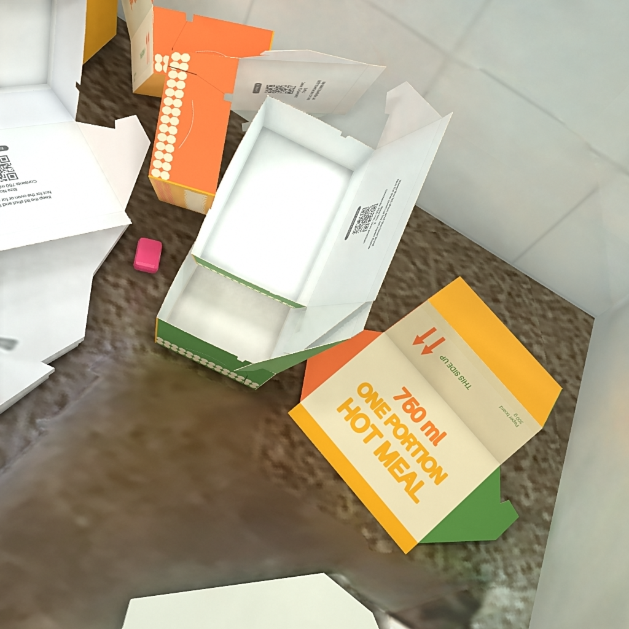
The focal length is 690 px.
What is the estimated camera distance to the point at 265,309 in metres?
0.695

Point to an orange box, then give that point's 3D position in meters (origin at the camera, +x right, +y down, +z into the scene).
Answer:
(197, 129), at (-0.094, -0.149, 0.559)

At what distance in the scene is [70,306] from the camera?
599mm

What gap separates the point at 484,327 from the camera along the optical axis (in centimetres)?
69.4

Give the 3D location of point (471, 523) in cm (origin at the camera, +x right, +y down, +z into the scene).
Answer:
(14.6, 19.4, 64.5)

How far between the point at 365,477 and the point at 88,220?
0.334m

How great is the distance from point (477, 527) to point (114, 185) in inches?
17.81

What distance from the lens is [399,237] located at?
1.724ft

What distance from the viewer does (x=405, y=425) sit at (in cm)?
65.7

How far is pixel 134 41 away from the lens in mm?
730

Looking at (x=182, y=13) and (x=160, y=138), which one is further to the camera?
(x=182, y=13)

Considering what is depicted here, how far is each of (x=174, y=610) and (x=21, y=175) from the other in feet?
1.212

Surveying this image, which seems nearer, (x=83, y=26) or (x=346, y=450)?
(x=83, y=26)

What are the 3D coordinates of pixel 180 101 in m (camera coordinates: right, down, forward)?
(-0.108, -0.172, 0.558)

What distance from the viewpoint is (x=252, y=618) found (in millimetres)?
549

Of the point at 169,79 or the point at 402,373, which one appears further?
the point at 402,373

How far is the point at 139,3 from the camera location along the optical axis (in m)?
0.659

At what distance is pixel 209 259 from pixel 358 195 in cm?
15.5

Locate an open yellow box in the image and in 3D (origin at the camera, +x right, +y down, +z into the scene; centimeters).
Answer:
(400, 454), at (8.0, 13.1, 65.0)
